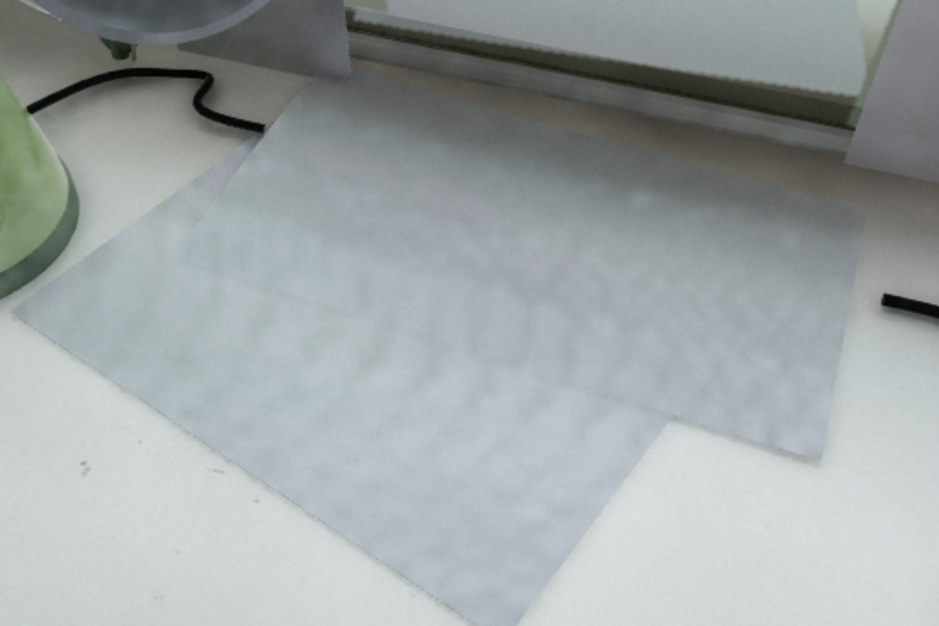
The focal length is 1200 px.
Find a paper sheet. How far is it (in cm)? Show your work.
Pixel: (512, 244)
Edge pixels: (251, 153), (843, 335)
Size in pixels = √((843 − 251)² + (335 − 153)²) = 619 px
Actual size ≈ 29.4 cm
Depth = focal length × actual size ÷ size in pixels = 1200 × 29.4 ÷ 619 = 57.0 cm
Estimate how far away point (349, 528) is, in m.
0.455
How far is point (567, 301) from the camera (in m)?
0.544
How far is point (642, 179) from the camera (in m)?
0.610
